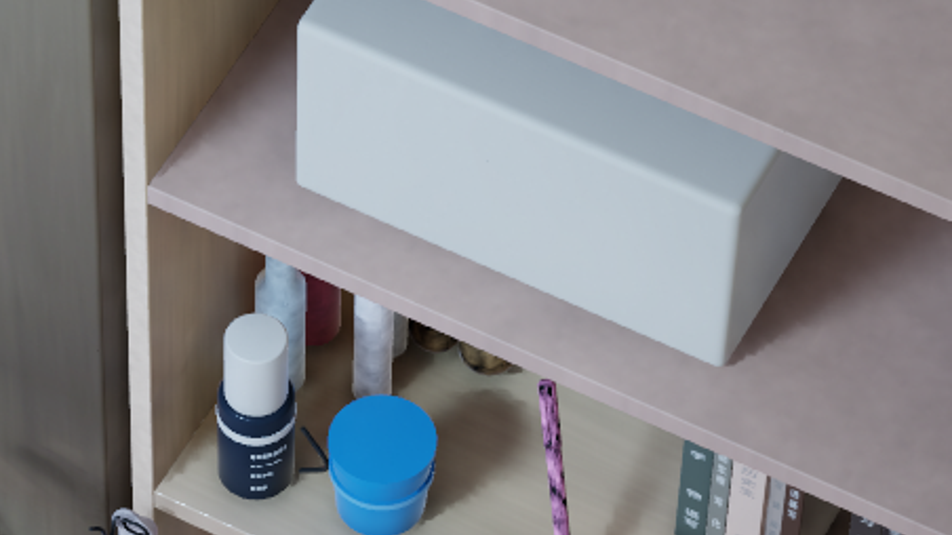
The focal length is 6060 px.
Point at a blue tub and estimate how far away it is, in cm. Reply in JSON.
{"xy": [371, 458], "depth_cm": 400.2}
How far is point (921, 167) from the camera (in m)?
3.413
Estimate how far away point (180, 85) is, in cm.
378.6
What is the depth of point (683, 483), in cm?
400.0
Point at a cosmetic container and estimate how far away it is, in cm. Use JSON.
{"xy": [245, 422], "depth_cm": 400.2}
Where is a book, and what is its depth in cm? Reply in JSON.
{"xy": [693, 460], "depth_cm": 397.3}
